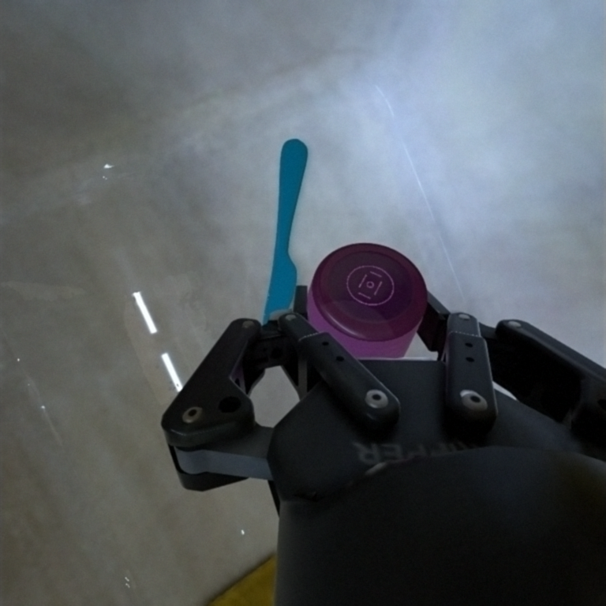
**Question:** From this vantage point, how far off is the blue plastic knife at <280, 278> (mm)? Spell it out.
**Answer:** Two hundred thirty-nine millimetres.

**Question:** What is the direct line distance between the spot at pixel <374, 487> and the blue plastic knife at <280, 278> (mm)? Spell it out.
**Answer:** Two hundred seven millimetres.

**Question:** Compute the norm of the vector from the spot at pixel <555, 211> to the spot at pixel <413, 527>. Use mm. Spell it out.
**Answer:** Two hundred twenty-four millimetres.

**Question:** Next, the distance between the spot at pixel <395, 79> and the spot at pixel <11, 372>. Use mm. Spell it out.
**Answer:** Three hundred ninety-two millimetres.

